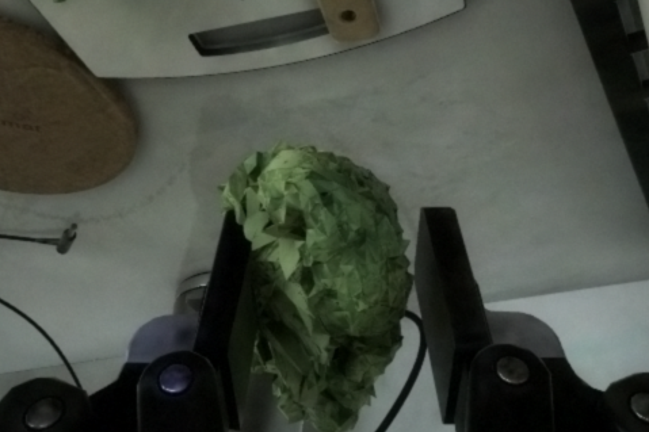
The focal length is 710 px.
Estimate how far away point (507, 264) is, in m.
0.595
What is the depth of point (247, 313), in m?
0.132
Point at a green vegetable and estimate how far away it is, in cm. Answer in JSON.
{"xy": [321, 205], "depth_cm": 11.8}
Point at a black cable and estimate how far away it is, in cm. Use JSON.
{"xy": [68, 237], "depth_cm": 58.3}
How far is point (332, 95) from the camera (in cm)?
42.7
